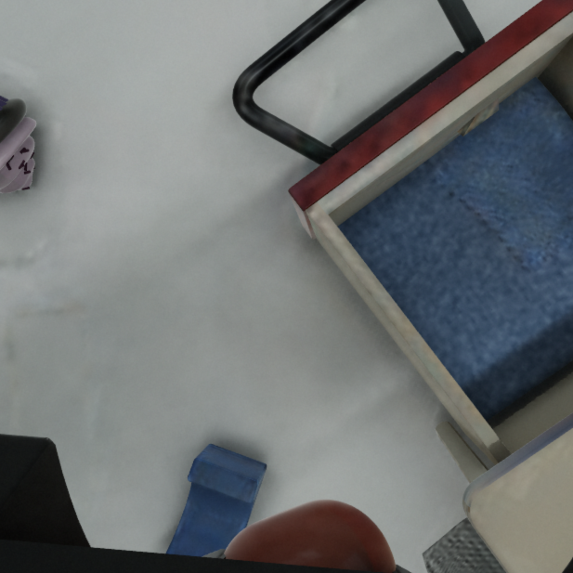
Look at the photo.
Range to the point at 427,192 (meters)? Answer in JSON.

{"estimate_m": 0.249}

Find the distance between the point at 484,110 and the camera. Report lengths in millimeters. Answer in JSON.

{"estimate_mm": 226}

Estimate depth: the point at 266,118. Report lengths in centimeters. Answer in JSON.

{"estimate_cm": 25.3}

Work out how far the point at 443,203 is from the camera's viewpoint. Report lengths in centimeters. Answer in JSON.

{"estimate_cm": 24.9}

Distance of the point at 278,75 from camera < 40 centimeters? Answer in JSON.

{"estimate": true}

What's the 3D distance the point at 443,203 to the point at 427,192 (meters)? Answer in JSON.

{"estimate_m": 0.008}

